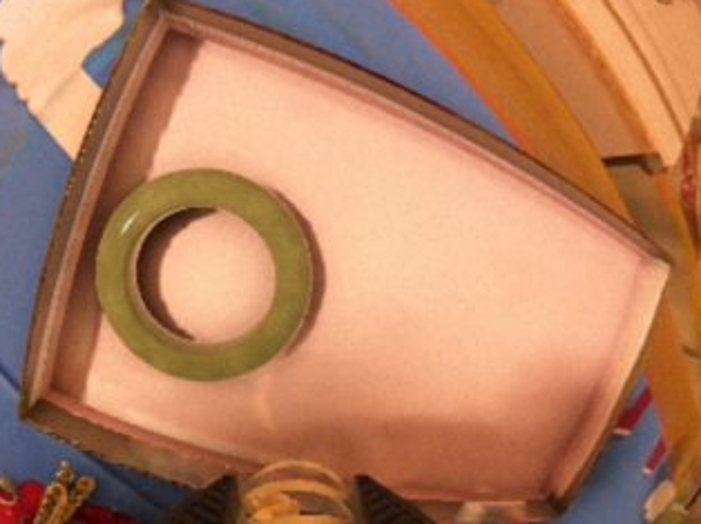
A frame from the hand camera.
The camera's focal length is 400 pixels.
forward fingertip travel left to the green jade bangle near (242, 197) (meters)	0.034
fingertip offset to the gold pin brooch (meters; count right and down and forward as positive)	-0.118, 0.057, 0.030
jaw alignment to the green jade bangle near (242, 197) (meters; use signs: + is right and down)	-0.019, -0.102
